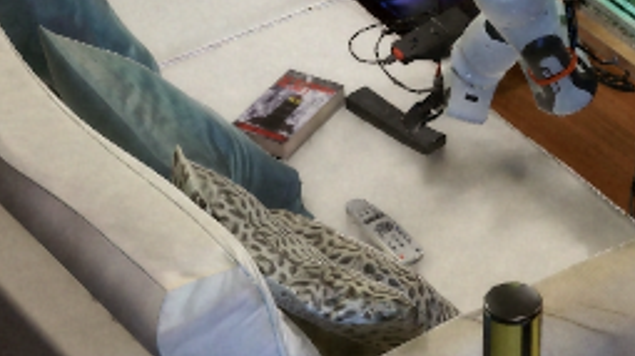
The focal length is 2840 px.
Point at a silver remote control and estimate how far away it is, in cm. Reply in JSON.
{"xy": [399, 242], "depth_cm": 420.2}
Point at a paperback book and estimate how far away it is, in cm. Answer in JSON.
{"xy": [290, 93], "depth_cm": 448.7}
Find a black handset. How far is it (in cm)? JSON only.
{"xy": [437, 140], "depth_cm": 439.2}
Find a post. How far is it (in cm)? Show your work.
Position in the image: (501, 334)
Endpoints: (483, 328), (539, 328)
Span in pixels = 539 - 483 = 56 px
Real span ≈ 6.4 cm
Depth = focal length * real span / span in pixels = 2840 * 6.4 / 56 = 324.6 cm
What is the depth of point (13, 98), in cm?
389.9
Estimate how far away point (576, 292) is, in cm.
383.3
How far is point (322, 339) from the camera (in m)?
4.043
